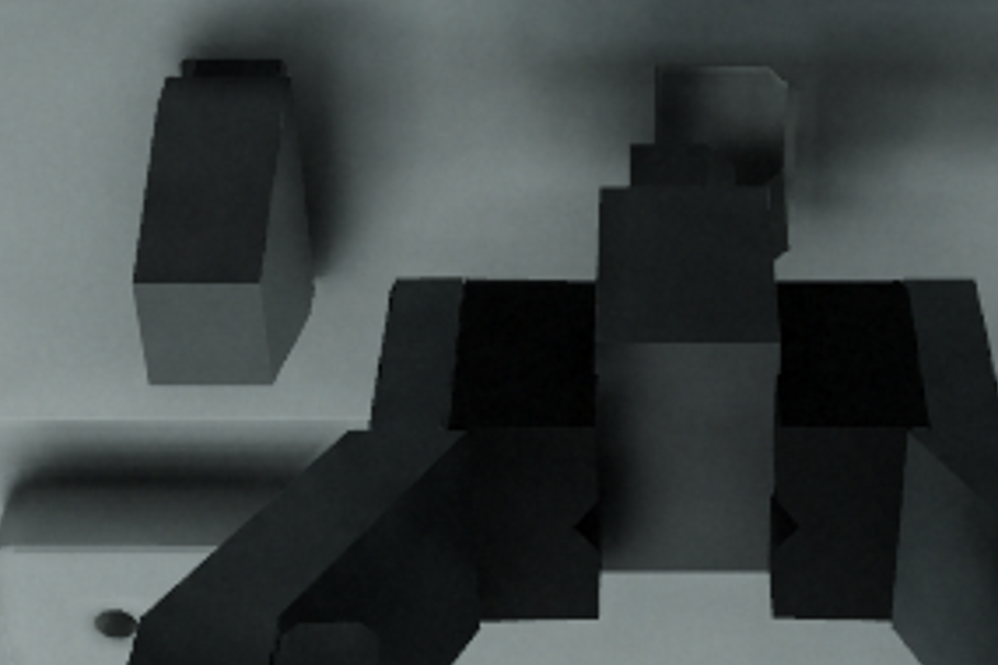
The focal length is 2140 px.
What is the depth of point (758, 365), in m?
0.139
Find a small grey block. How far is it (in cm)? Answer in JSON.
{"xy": [698, 267], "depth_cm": 14.5}
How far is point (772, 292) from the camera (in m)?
0.143
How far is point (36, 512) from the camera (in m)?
0.191
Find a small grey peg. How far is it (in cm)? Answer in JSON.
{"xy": [218, 274], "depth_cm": 14.9}
